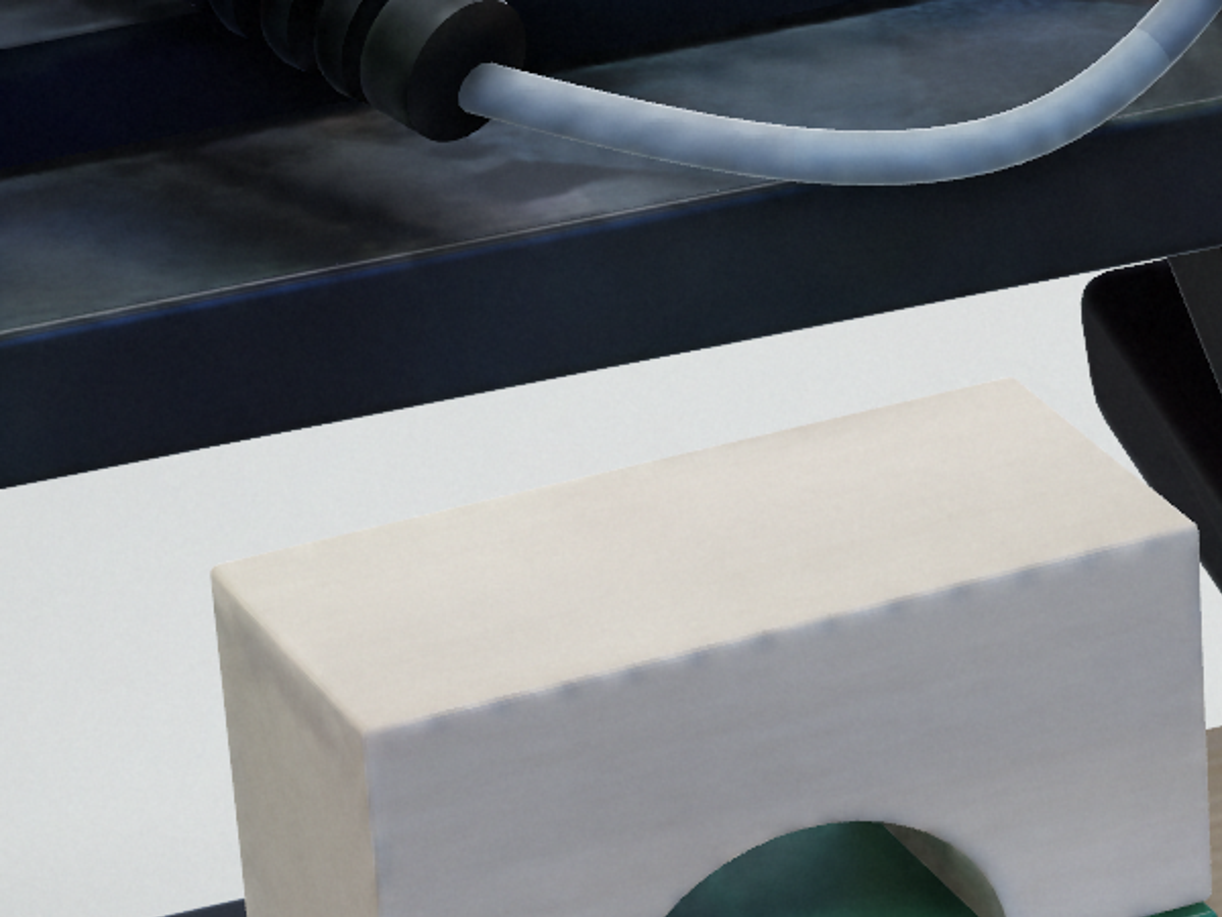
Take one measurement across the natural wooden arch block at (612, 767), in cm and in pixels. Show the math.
Actual size ≈ 6.7 cm
Opposite edges: (240, 857), (1201, 627)
Size in the image = √((1201 − 240)² + (857 − 627)²) = 988 px
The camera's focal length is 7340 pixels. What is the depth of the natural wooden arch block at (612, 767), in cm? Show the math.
Depth = focal length × actual size ÷ size in the image = 7340 × 6.7 ÷ 988 = 49.8 cm
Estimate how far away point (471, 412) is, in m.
2.40
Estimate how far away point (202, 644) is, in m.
2.26
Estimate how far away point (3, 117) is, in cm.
73.2
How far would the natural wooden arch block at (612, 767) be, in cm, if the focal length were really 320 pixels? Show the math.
Depth = focal length × actual size ÷ size in the image = 320 × 6.7 ÷ 988 = 2.2 cm
